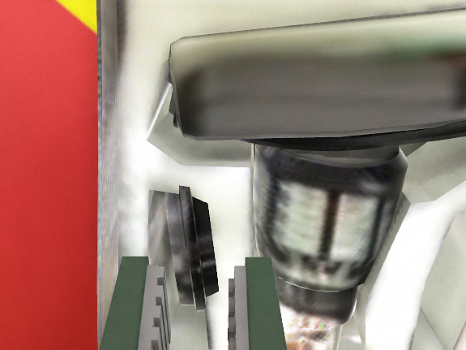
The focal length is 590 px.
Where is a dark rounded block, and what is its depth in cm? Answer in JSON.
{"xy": [359, 96], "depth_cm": 12.5}
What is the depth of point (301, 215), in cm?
13.7
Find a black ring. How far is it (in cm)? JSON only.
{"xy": [183, 244], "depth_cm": 13.8}
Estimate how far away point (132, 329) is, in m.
0.10
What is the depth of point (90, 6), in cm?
17.1
